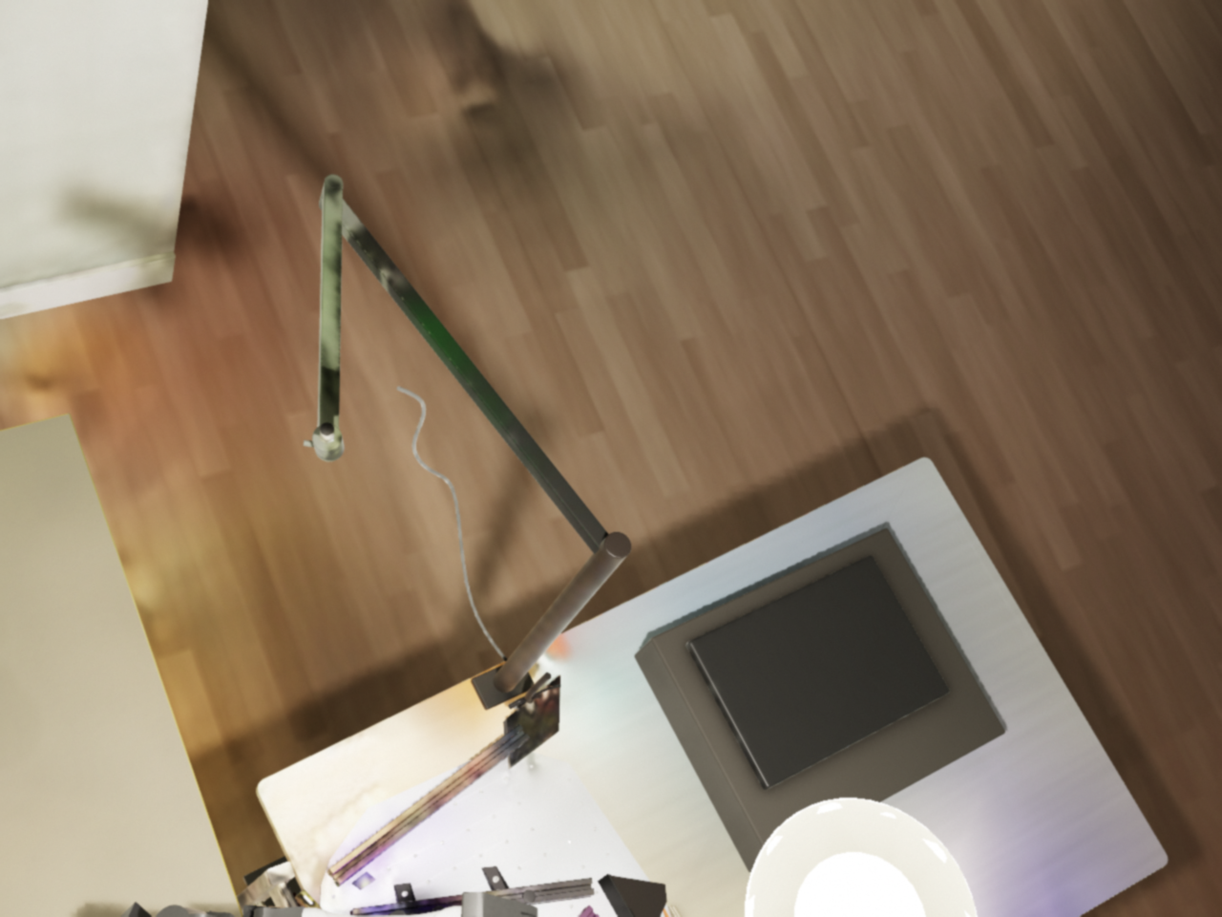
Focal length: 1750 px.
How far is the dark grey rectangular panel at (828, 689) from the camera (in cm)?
251.2
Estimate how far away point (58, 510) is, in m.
2.363
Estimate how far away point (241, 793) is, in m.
3.187
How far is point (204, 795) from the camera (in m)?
3.167
